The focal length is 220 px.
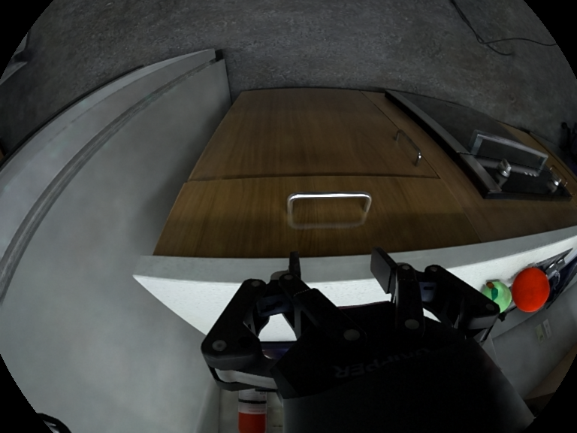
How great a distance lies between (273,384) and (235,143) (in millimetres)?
431

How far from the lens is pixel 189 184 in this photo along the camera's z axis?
0.333m

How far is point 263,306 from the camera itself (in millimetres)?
114

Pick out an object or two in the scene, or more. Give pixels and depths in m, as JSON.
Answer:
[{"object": "light grey panel", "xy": [68, 146], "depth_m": 0.155}, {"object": "oven door", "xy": [445, 121], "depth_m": 0.490}, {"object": "red plush toy", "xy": [529, 281], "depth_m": 0.208}]

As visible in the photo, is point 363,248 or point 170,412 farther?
point 170,412

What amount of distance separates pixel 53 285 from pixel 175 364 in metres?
0.325

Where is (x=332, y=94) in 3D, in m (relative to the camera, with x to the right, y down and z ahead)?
(0.153, -0.425, 0.676)

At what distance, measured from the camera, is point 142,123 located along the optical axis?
299 mm

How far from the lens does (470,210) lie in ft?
0.916

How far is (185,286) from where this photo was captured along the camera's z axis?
0.670ft

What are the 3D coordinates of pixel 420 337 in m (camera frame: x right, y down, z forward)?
(0.050, 0.046, 0.065)

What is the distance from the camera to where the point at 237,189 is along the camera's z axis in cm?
31.7

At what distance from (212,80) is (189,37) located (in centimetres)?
31.4

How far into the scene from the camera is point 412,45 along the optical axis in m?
0.638

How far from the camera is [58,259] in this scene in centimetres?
14.1

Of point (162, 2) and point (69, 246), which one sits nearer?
point (69, 246)

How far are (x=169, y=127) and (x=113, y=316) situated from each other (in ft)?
1.224

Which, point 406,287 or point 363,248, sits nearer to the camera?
point 406,287
